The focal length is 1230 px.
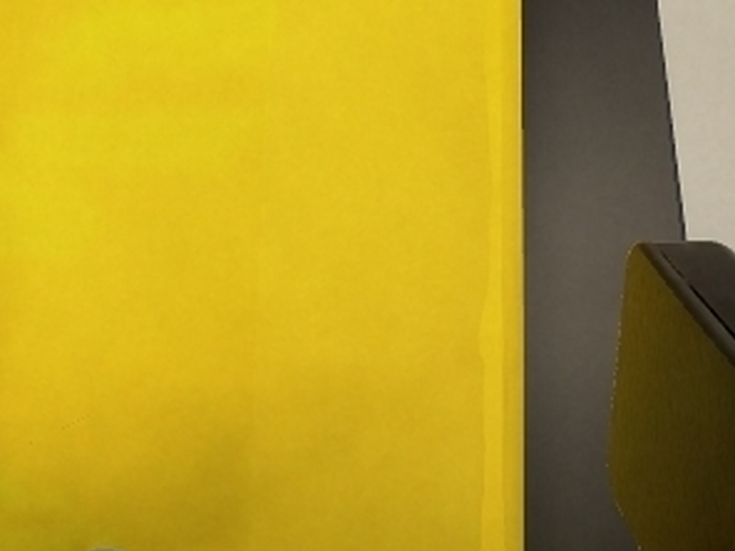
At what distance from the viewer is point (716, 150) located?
1.03m

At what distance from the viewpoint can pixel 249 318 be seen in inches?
7.10

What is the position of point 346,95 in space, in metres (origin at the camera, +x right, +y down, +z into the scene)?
(-0.003, -0.028, 0.190)

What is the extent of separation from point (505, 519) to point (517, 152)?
0.06m

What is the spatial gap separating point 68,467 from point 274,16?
7.4 cm

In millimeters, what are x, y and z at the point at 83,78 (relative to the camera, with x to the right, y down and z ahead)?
(-43, -30, 182)

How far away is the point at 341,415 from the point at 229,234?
1.24 inches

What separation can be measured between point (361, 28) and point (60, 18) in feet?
0.15

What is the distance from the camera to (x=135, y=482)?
0.578ft

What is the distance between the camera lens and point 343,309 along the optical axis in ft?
0.61

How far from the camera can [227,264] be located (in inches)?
7.13

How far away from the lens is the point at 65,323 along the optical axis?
0.583ft

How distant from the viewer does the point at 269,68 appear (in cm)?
18.4

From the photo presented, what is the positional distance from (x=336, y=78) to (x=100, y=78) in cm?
3.6

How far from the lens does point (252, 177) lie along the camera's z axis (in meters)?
0.18

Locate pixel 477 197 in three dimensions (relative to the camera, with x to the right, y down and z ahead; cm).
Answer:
(1.7, -1.3, 19.8)

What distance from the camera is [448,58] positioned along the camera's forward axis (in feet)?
0.65
